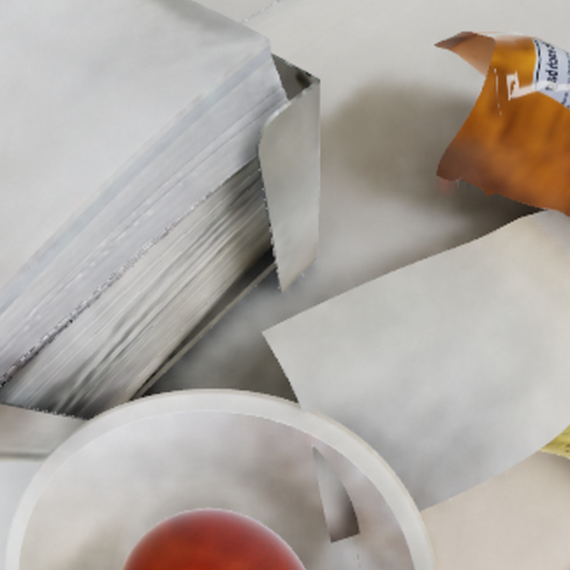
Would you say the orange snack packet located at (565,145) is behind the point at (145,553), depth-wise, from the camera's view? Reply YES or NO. YES
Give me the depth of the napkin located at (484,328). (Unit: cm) ~14.5 centimeters
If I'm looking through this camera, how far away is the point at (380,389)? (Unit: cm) ~13.7 centimeters
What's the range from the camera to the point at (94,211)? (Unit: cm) ~9.1 centimeters
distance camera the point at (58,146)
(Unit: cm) ~9.1 centimeters
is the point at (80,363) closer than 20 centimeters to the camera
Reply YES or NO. YES
